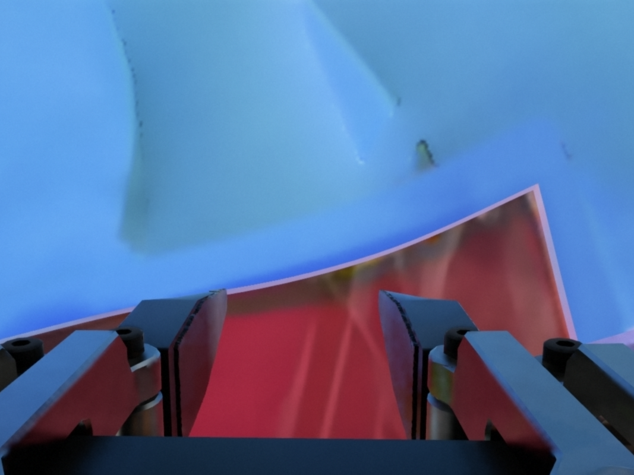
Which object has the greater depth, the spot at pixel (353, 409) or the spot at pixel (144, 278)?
The spot at pixel (144, 278) is farther.
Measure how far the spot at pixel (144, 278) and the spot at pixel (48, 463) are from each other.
Roughly 18.4 centimetres in a straight line.
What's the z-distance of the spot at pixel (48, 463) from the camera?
6.3 centimetres or so.
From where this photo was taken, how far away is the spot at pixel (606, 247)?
Depth: 22.0 centimetres.
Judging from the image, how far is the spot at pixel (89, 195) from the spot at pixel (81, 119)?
The distance is about 3.0 centimetres.
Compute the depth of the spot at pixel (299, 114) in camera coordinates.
Depth: 24.2 centimetres.
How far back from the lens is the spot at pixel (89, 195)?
Estimated at 25.1 centimetres.
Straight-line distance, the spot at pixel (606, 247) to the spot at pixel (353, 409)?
About 10.1 centimetres.
